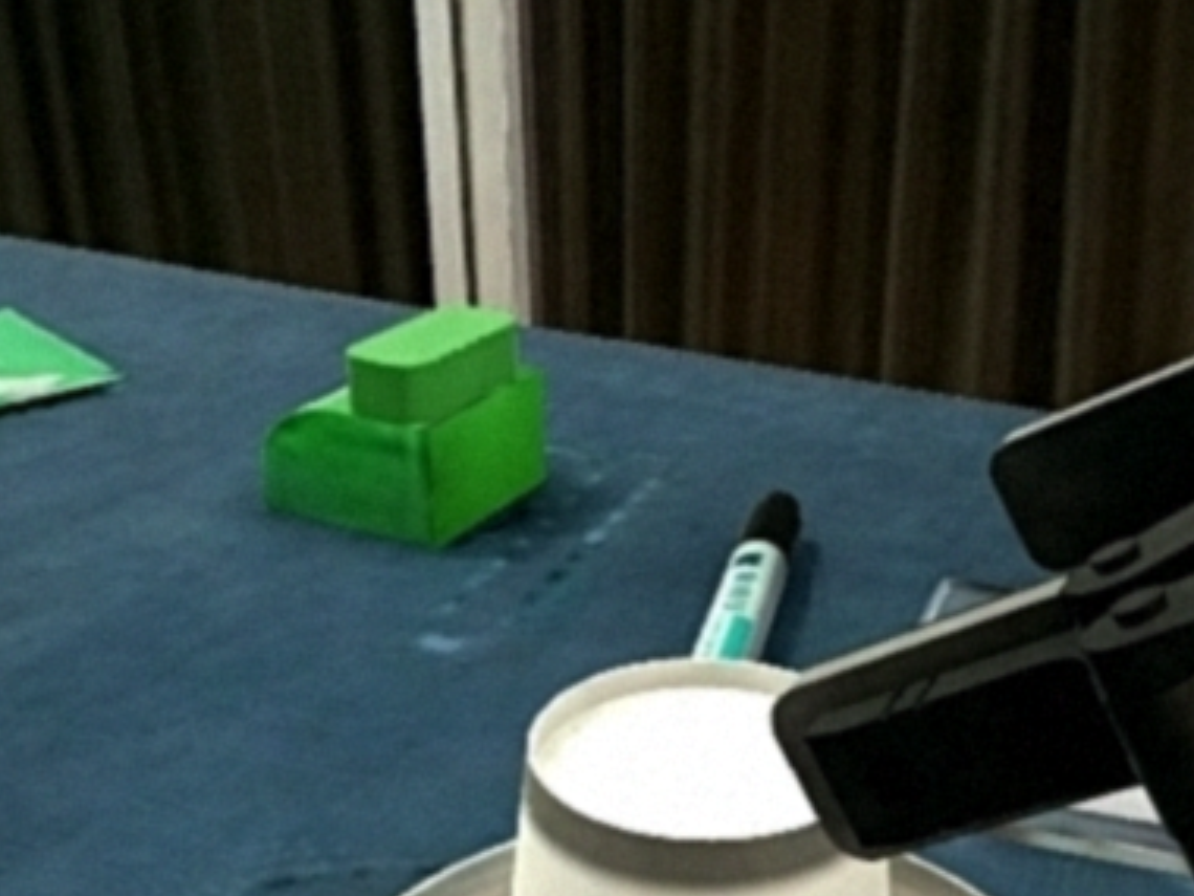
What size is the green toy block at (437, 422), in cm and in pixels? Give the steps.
Actual size ≈ 9.1 cm
Edge pixels: (279, 512), (535, 367)
Apparent size = √((535 - 279)² + (512 - 367)²) = 294 px
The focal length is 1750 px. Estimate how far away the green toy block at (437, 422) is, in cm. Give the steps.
Distance from the camera = focal length × actual size / apparent size = 1750 × 9.1 / 294 = 54.2 cm
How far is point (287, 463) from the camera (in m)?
0.530
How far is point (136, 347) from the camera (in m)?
0.681
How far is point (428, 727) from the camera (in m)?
0.426
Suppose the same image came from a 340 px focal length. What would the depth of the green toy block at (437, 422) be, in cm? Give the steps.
Distance from the camera = focal length × actual size / apparent size = 340 × 9.1 / 294 = 10.5 cm
